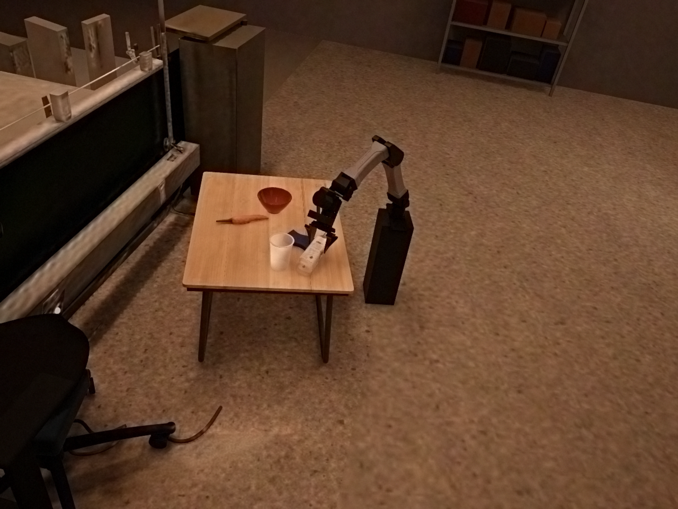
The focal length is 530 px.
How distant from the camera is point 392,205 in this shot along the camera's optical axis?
7.513 ft

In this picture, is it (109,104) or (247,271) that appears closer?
(247,271)

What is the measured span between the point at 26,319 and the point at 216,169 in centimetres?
150.0

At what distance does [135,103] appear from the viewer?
2348 millimetres

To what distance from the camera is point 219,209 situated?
86.31 inches

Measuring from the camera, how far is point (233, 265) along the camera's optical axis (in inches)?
75.36

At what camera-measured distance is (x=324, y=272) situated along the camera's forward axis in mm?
1952

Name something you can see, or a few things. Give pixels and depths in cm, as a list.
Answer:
- reddish bowl (271,202): 226.0 cm
- white tub (279,251): 185.6 cm

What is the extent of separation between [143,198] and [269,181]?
552 mm

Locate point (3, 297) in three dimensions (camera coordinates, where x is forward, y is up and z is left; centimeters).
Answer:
(178.9, -14.6, 113.5)

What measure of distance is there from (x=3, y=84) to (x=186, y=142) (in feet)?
2.64

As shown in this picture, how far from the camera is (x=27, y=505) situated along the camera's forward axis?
1.08 meters

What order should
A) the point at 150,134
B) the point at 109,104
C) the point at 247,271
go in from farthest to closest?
1. the point at 150,134
2. the point at 109,104
3. the point at 247,271

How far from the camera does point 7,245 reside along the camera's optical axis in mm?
1751

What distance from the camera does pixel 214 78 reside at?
8.401ft

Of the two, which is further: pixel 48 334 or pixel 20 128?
pixel 20 128

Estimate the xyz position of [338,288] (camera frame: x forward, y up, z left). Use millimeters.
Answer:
(1891, -122, 1)

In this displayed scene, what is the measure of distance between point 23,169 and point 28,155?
52 millimetres
